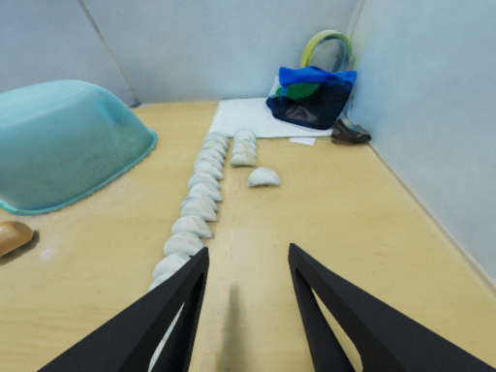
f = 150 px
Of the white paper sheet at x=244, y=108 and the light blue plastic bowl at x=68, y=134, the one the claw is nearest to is the light blue plastic bowl.
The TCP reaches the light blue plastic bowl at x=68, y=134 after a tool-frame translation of 221 mm left, 72 mm up and 124 mm forward.
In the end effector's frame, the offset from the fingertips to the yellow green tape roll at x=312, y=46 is 125 mm right, 218 mm up and 272 mm forward.
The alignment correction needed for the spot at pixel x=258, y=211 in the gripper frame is 14 mm right and 20 mm down.
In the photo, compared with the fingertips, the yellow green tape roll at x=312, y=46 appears higher.
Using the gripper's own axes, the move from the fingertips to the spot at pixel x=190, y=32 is 111 mm left, 261 mm up and 326 mm forward.
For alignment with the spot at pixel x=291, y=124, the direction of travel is right.
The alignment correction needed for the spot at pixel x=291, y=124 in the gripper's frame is 94 mm right and 85 mm up.
